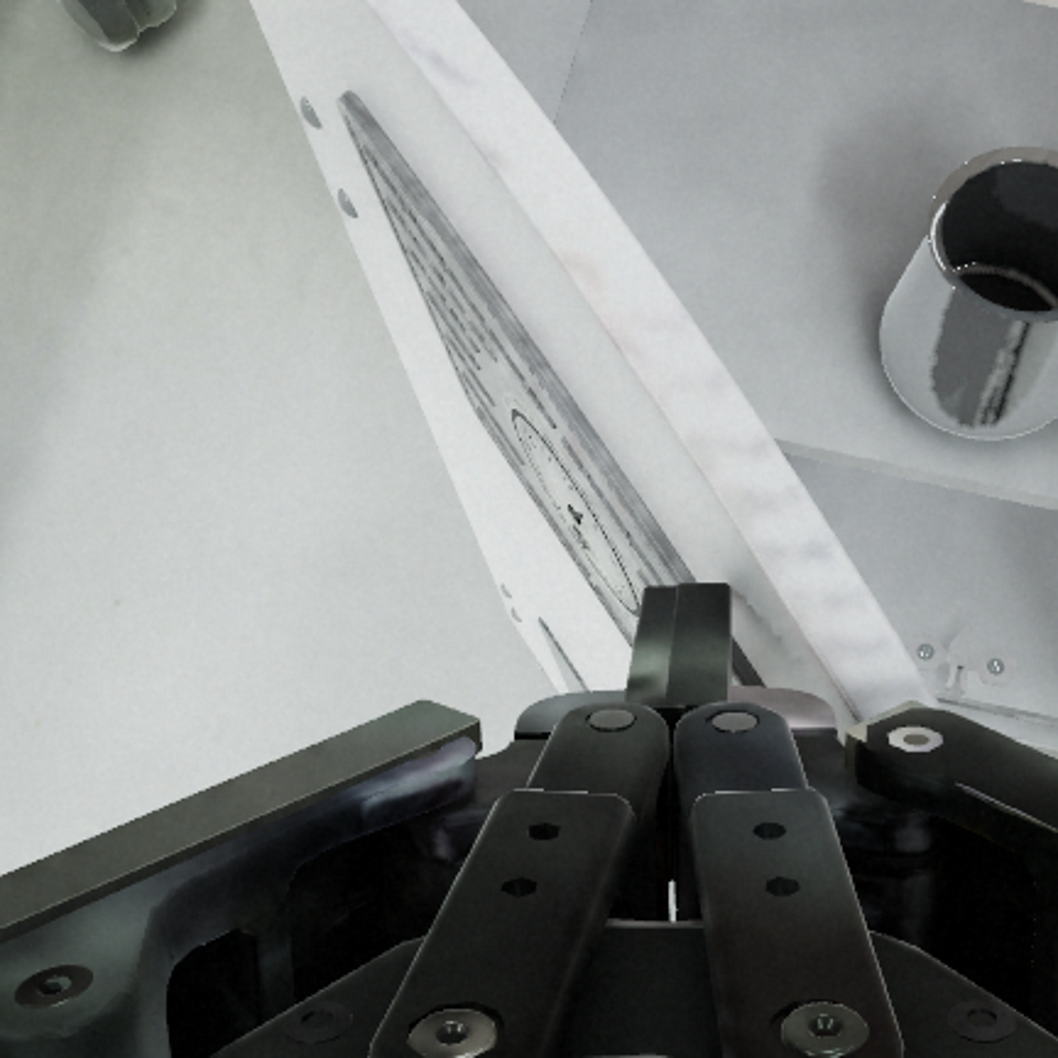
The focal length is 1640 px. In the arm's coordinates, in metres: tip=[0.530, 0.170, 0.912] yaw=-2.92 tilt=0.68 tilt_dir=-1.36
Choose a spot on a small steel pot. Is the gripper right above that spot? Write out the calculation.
Small steel pot: pixel (975, 282)
Where the gripper would land: (714, 1001)
Error right in the picture ~ 0.082 m
Error up in the picture ~ 0.179 m
Picture right, in the arm's axes = (cos(yaw), sin(yaw)) = (cos(-2.92), sin(-2.92)) = (-0.976, -0.220)
Picture up, in the arm's axes = (-sin(yaw), cos(yaw)) = (0.220, -0.976)
Move = error right * picture right + error up * picture up = 0.082 * (-0.976, -0.220) + 0.179 * (0.220, -0.976) = (-0.041, -0.193) m
Target = tip + move = (0.530, 0.170) + (-0.041, -0.193) = (0.489, -0.023) m
Length of the move = sqrt((-0.041)**2 + (-0.193)**2) = 0.197 m
Lined up (within 0.02 m)? 0.197 >= 0.02, so no
